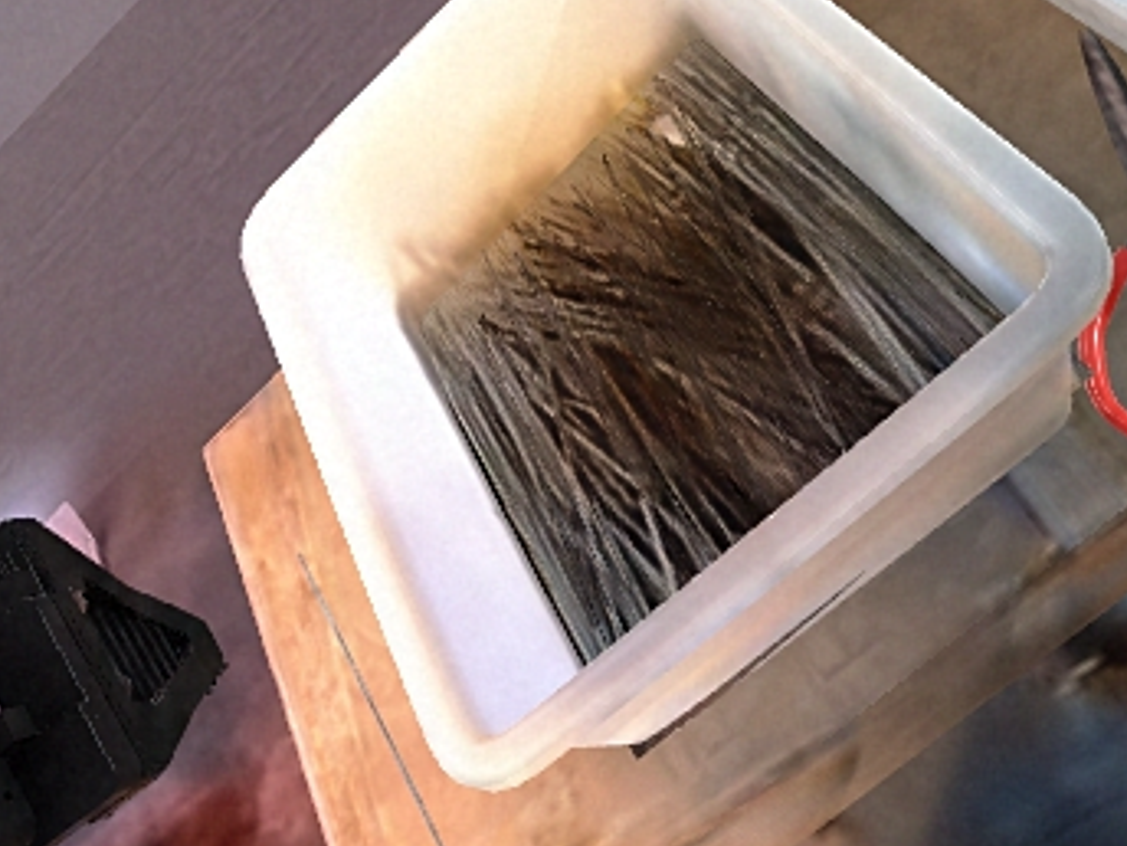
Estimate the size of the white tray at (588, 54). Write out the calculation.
Actual span ≈ 32.3 cm
Opposite edges: (370, 599), (907, 62)
Apparent span = √((907 - 370)² + (599 - 62)²) = 759 px
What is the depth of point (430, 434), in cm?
67.6
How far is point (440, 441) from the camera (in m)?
0.678
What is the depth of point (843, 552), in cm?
50.1
